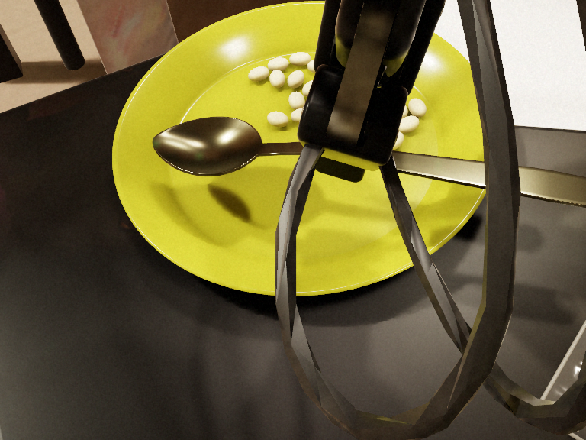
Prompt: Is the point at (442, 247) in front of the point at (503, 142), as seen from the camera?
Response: no

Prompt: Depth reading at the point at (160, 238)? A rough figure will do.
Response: roughly 12 inches

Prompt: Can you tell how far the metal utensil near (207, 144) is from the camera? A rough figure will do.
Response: roughly 13 inches

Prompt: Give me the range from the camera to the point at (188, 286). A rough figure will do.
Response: roughly 12 inches

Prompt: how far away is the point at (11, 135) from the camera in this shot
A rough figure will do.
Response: roughly 15 inches

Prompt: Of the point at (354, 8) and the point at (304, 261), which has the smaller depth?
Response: the point at (354, 8)

